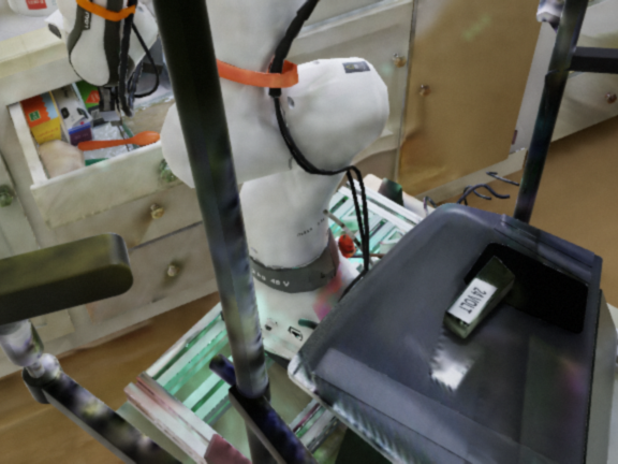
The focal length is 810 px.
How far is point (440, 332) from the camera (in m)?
0.896
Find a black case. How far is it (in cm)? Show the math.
Position in the image: (369, 343)
Edge pixels: (319, 323), (593, 350)
Span in the image = sqrt((593 - 319)^2 + (350 - 323)^2) = 275 px
Physical span: about 29.4 cm
Distance from the camera = focal length * physical span / span in the image = 810 * 29.4 / 275 = 86.6 cm
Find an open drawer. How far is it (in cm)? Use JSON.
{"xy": [88, 199], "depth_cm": 139.0}
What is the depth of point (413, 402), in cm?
84.3
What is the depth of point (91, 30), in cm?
105.6
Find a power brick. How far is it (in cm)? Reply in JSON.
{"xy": [496, 272], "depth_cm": 91.1}
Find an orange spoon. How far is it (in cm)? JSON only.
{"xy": [146, 140], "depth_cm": 149.6}
